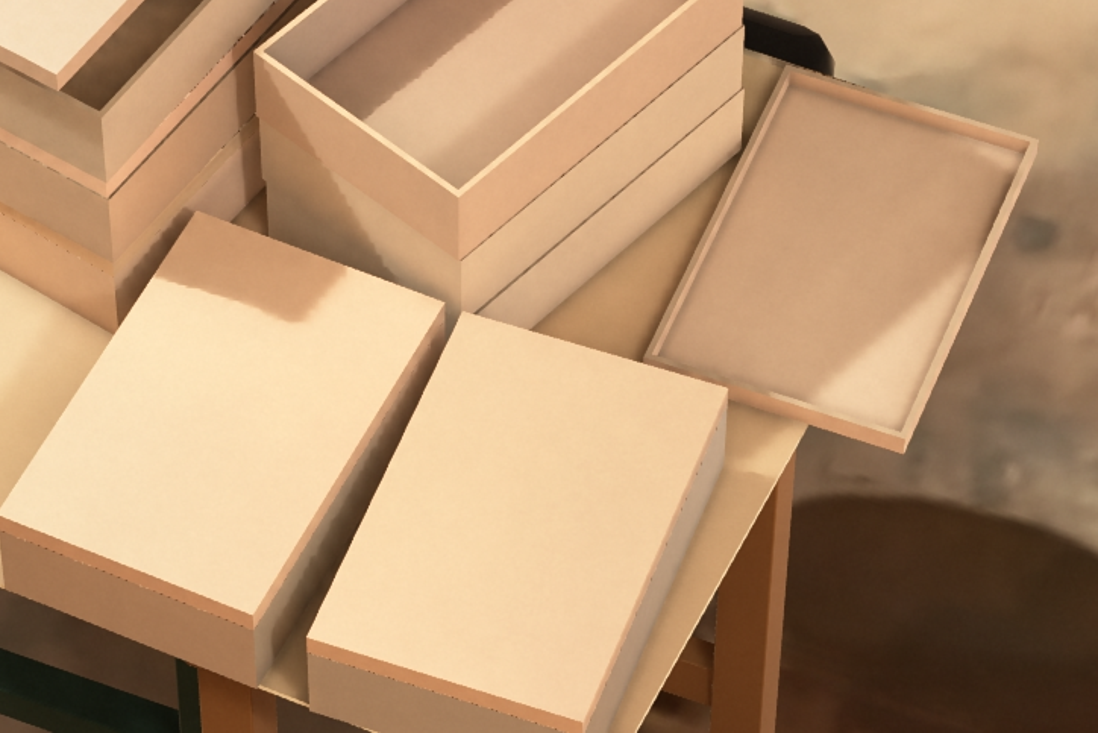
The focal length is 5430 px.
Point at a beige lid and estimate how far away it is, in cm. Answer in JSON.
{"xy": [819, 196], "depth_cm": 470.8}
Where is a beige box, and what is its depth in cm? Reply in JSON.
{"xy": [408, 252], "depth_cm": 452.1}
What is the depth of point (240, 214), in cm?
471.3
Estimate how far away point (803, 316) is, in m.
4.62
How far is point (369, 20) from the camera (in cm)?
461.1
